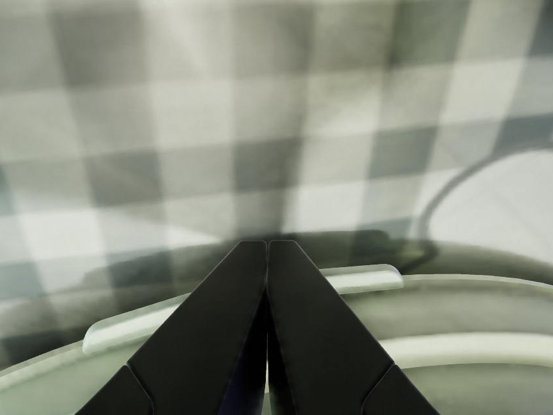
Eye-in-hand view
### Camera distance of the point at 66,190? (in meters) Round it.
The camera is 0.08 m from the point at 66,190.

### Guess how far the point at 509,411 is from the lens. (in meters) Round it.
Approximately 0.10 m.

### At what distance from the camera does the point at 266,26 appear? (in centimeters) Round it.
The camera is 7 cm from the point at 266,26.

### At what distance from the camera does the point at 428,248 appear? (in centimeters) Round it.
Roughly 11 cm from the viewpoint.

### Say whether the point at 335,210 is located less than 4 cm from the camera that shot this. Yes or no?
No

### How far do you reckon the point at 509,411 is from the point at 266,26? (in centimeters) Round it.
Best guess: 8 cm.

